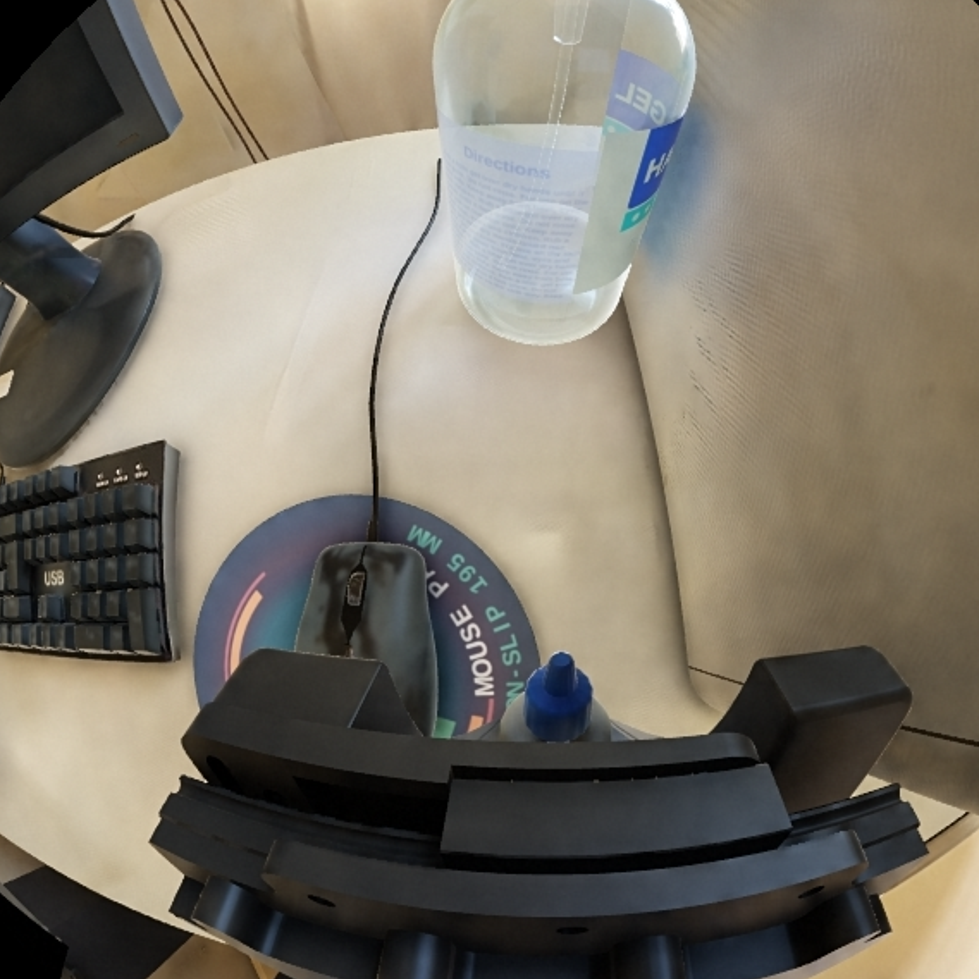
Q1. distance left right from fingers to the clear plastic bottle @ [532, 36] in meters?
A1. 0.007 to the left

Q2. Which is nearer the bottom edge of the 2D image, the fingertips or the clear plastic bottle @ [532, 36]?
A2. the fingertips

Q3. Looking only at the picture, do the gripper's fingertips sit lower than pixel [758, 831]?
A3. no

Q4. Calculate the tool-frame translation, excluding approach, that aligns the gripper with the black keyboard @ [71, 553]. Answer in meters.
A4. 0.287 to the left, 0.034 up

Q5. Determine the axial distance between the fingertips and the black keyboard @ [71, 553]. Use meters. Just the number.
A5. 0.041

